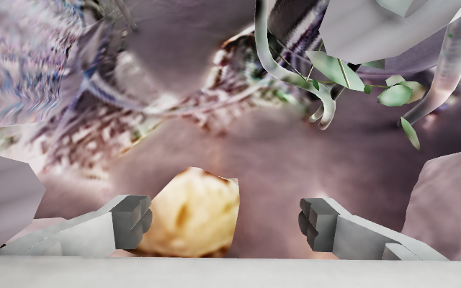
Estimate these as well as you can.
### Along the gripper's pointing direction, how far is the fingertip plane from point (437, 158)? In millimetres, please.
33 millimetres

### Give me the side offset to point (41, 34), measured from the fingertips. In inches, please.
left: 7.6 inches

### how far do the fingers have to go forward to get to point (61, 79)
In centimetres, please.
12.9 centimetres

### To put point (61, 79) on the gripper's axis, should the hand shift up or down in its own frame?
up

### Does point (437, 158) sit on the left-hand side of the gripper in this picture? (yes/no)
no

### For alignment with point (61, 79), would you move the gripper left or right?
left

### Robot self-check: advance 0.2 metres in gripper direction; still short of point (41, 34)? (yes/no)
no

